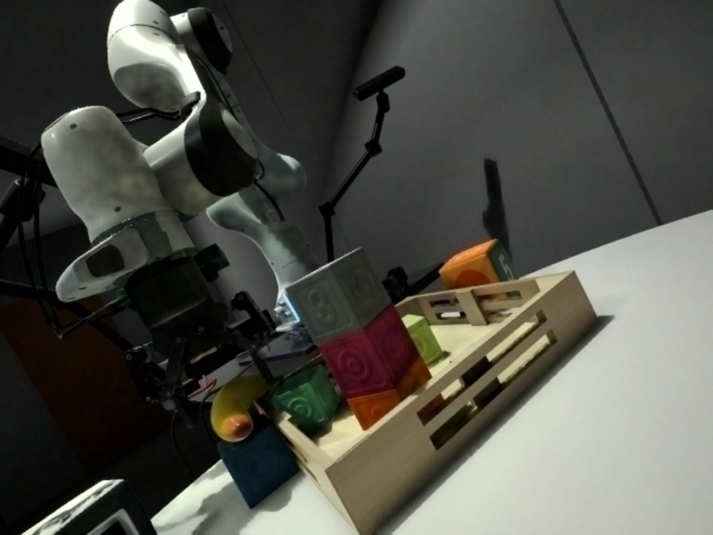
camera-to-green block at pixel (312, 404) distance:
0.443 m
camera range gap the blue block at pixel (267, 460) over the pink block at pixel (360, 358):
0.061 m
the gray block at pixel (349, 290) camera range:
0.302 m
viewer distance to the yellow banana at pixel (226, 417):
0.355 m
the point at (355, 215) range from camera:
2.180 m
viewer distance to the point at (214, 82):
0.546 m
the point at (515, 253) behind the point at (667, 370) (depth):
1.221 m
